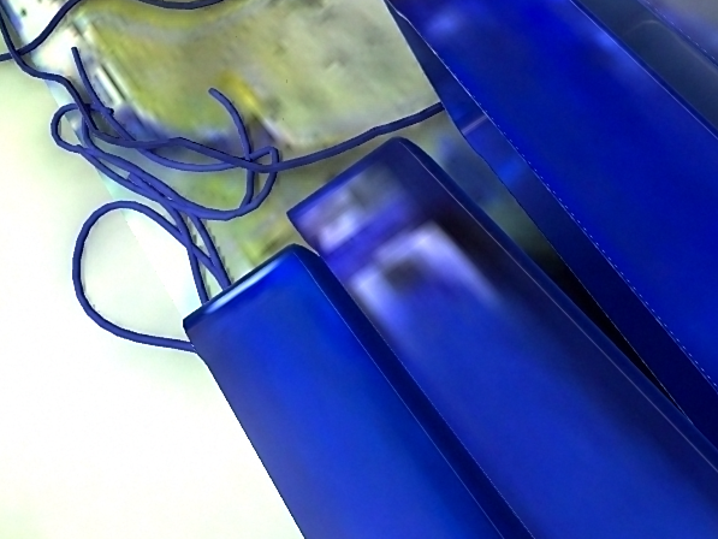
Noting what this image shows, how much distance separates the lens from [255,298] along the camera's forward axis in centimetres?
16.6

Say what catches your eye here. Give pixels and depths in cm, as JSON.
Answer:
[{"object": "loose blue cord", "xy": [385, 128], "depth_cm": 25.1}, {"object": "blue case", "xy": [713, 243], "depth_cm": 13.2}]

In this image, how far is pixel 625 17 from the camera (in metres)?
0.225

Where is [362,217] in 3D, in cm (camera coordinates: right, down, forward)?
(0.1, -1.1, 16.2)

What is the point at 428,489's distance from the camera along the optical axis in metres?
0.138

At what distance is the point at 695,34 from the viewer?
14.5 cm

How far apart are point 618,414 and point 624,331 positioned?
0.265ft

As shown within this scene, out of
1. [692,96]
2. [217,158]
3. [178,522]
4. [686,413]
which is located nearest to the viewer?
[686,413]

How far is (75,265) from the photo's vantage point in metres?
0.296

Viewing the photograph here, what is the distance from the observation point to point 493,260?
14.8 cm

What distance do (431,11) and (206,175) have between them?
0.141 m

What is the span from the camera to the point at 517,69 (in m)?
0.159

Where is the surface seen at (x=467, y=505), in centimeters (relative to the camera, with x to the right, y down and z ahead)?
(1.9, 4.2, 13.5)

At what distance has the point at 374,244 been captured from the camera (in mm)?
158

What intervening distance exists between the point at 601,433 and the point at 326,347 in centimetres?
5.6

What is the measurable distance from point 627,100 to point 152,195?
198 millimetres

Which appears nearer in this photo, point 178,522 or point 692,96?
point 692,96

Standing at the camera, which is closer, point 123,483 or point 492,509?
point 492,509
